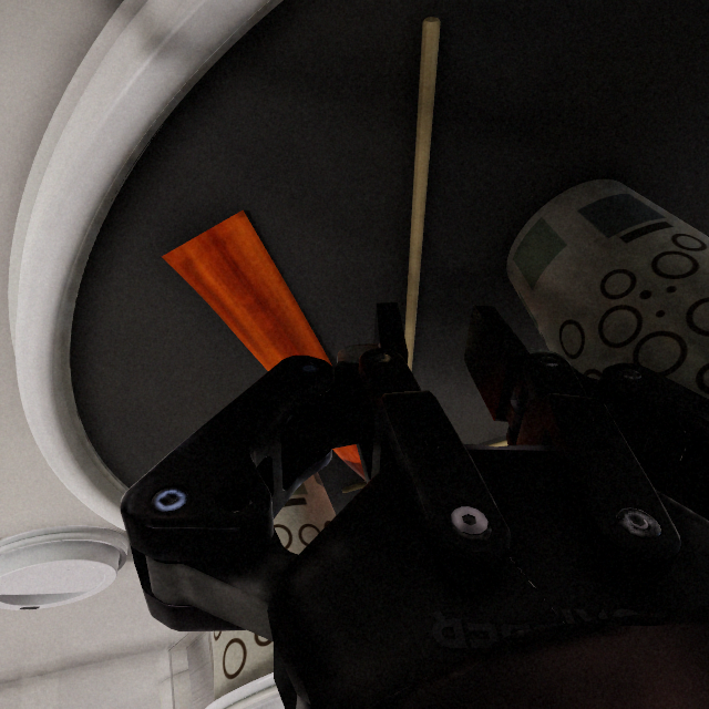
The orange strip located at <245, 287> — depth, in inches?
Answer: Roughly 7.0 in
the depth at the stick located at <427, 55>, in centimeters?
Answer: Roughly 13.8 cm
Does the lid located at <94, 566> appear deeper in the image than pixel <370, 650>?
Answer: Yes
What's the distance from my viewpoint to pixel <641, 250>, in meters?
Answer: Roughly 0.167 m
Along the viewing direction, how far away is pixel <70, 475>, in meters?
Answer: Roughly 0.218 m
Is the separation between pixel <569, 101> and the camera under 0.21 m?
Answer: Yes
